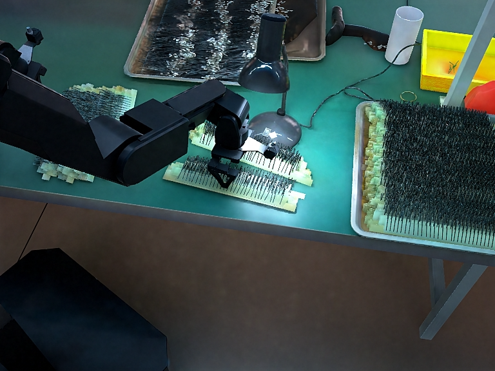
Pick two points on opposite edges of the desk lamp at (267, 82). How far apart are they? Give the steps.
True size ≈ 10.3 cm
Opposite edges: (242, 86), (290, 79)
Size in the image = √((290 − 242)² + (86 − 79)²) = 49 px
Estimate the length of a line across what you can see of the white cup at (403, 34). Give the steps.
True size ≈ 7.4 cm
Opposite edges: (390, 31), (416, 38)
Size in the image = √((416 − 390)² + (38 − 31)²) = 27 px
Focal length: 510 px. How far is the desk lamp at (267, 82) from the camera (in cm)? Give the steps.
Distance from the camera = focal length × true size / size in the image = 510 × 10.3 / 49 = 107.2 cm
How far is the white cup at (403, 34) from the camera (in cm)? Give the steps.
Distance from the camera = focal length × true size / size in the image = 510 × 7.4 / 27 = 139.8 cm
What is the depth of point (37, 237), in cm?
198.8
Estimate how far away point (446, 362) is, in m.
1.71
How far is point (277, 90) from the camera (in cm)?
107.1
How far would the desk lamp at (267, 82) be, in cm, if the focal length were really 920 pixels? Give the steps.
Distance from the camera = focal length × true size / size in the image = 920 × 10.3 / 49 = 193.4 cm
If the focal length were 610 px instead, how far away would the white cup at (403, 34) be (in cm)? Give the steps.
Distance from the camera = focal length × true size / size in the image = 610 × 7.4 / 27 = 167.2 cm
